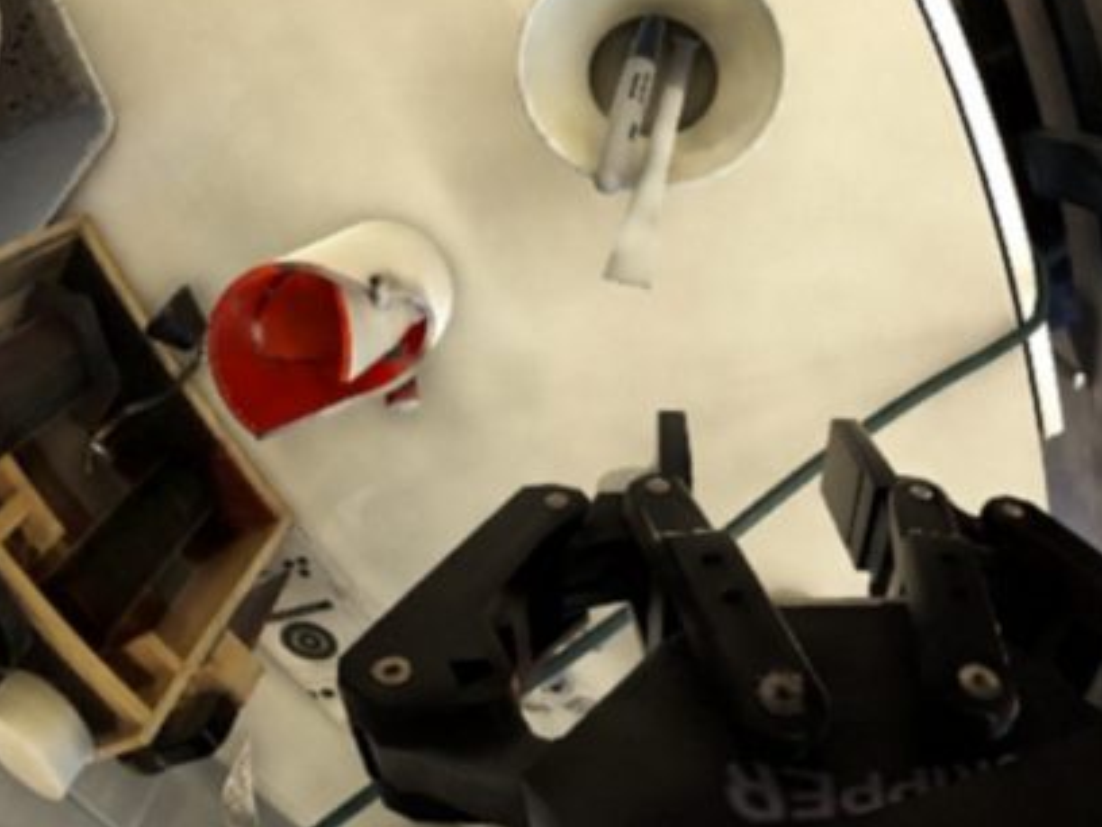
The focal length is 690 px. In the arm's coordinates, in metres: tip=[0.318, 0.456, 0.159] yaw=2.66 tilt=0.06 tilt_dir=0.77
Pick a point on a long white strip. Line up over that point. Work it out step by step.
Long white strip: pixel (638, 249)
Spot straight below the gripper: (704, 267)
Offset right in the picture ~ -0.031 m
Offset up in the picture ~ 0.039 m
Picture right, in the arm's axes = (cos(yaw), sin(yaw)) = (cos(2.66), sin(2.66)) = (-0.886, 0.463)
Picture up, in the arm's axes = (-sin(yaw), cos(yaw)) = (-0.463, -0.886)
Move = offset right * picture right + offset up * picture up = -0.031 * (-0.886, 0.463) + 0.039 * (-0.463, -0.886) = (0.009, -0.049) m
Target = tip + move = (0.318, 0.456) + (0.009, -0.049) = (0.327, 0.407) m
Distance to move = sqrt(0.009**2 + (-0.049)**2) = 0.050 m
Lined up to begin with (within 0.02 m)? 0.050 >= 0.02, so no
